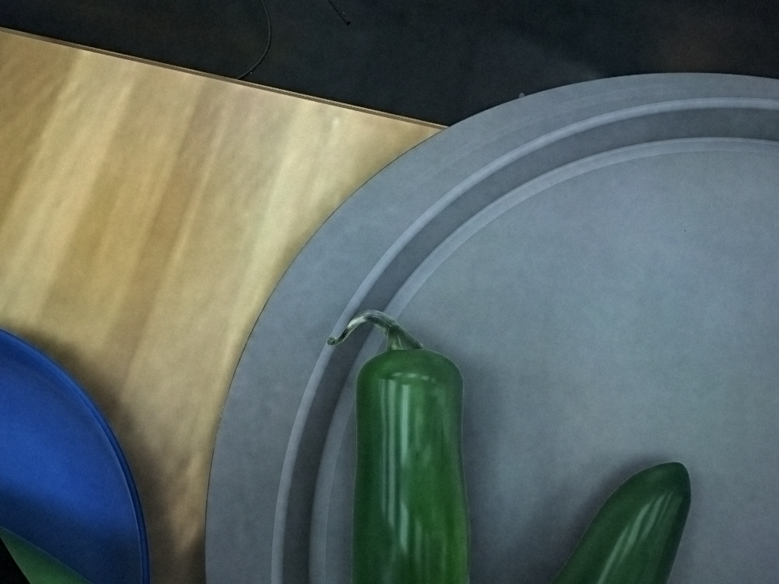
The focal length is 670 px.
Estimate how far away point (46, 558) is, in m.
0.184
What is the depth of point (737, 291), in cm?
23.5
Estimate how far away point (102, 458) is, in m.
0.224
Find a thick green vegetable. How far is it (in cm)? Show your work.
Location: (421, 467)
Opposite edges: (356, 452), (462, 442)
Span in the image = sqrt((462 - 356)^2 + (452 - 442)^2) = 106 px
Actual span ≈ 3.2 cm
Depth = focal length * actual span / span in the image = 670 * 3.2 / 106 = 20.2 cm
